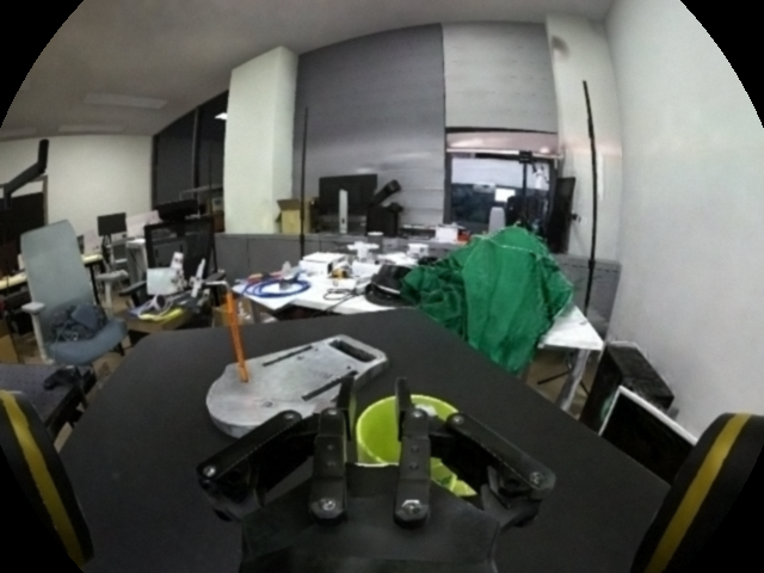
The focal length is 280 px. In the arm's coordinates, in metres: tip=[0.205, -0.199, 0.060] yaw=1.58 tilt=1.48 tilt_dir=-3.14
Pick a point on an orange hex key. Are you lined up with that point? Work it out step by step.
Orange hex key: at (228, 288)
Where the gripper would land if lowered vertically: (375, 501)
Offset right in the picture ≈ -0.188 m
Offset up in the picture ≈ 0.165 m
Picture right, in the arm's axes = (cos(yaw), sin(yaw)) = (cos(1.58), sin(1.58)) = (-0.009, 1.000)
Picture up, in the arm's axes = (-sin(yaw), cos(yaw)) = (-1.000, -0.009)
Move = offset right * picture right + offset up * picture up = -0.188 * (-0.009, 1.000) + 0.165 * (-1.000, -0.009) = (-0.163, -0.189) m
Target = tip + move = (0.205, -0.199) + (-0.163, -0.189) = (0.042, -0.388) m
Length of the move = sqrt((-0.163)^2 + (-0.189)^2) = 0.250 m
Lined up (within 0.02 m)? 0.250 >= 0.02, so no
